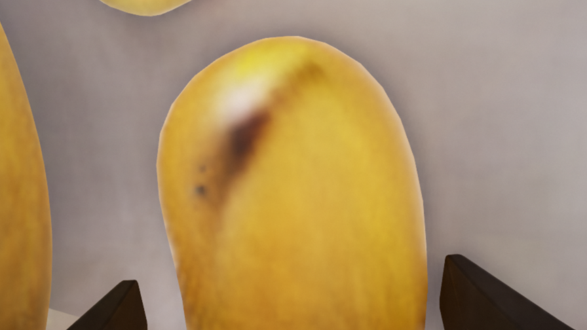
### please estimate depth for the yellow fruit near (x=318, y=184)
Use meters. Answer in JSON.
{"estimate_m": 0.082}

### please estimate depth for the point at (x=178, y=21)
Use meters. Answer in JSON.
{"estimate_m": 0.126}

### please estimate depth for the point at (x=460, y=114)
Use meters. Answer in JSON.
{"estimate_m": 0.115}

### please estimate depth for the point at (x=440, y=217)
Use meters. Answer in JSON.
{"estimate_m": 0.124}

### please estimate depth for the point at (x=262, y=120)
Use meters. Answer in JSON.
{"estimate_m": 0.084}

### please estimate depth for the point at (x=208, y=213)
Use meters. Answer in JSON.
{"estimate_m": 0.087}

